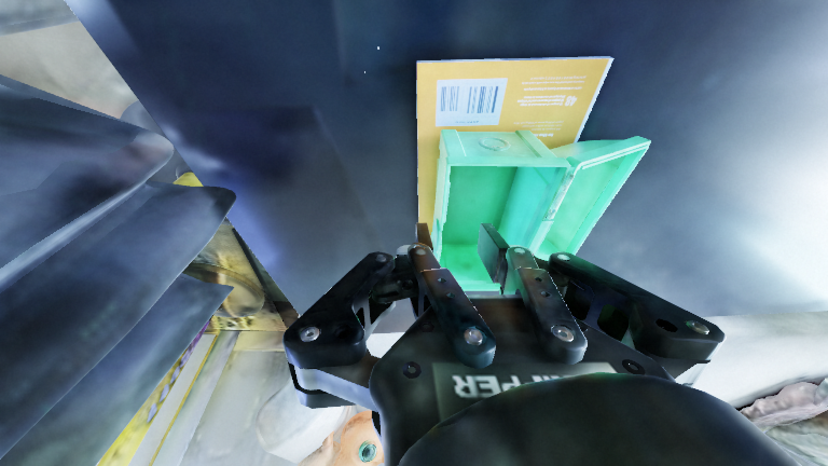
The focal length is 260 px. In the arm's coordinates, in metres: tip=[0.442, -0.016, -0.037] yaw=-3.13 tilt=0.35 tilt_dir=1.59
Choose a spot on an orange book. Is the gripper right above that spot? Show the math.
Orange book: at (446, 98)
Going straight down, the gripper lands at: (446, 206)
Gap right in the picture ≈ -0.001 m
Gap up in the picture ≈ 0.057 m
Picture right, in the arm's axes = (cos(yaw), sin(yaw)) = (cos(-3.13), sin(-3.13)) = (-1.000, -0.012)
Picture up, in the arm's axes = (-sin(yaw), cos(yaw)) = (0.012, -1.000)
Move = gap right * picture right + gap up * picture up = -0.001 * (-1.000, -0.012) + 0.057 * (0.012, -1.000) = (0.002, -0.057) m
Target = tip + move = (0.442, -0.016) + (0.002, -0.057) = (0.444, -0.073) m
Length of the move = sqrt(0.002^2 + (-0.057)^2) = 0.057 m
Lined up (within 0.02 m)? 0.057 >= 0.02, so no
